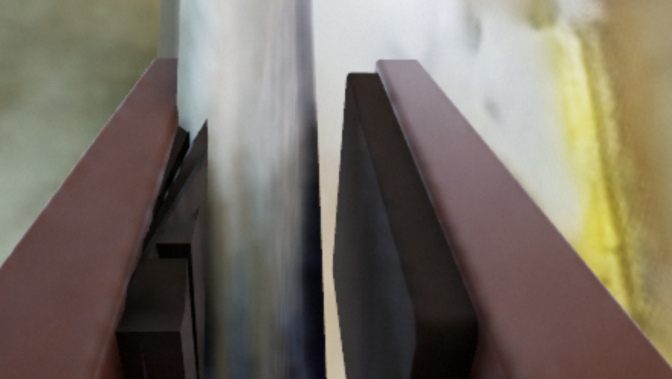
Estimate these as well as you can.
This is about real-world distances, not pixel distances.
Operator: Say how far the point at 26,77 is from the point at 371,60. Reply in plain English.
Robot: Just about 144 mm.
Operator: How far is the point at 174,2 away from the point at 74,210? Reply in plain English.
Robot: approx 135 mm
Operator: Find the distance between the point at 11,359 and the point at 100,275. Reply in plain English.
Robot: Close to 6 mm.
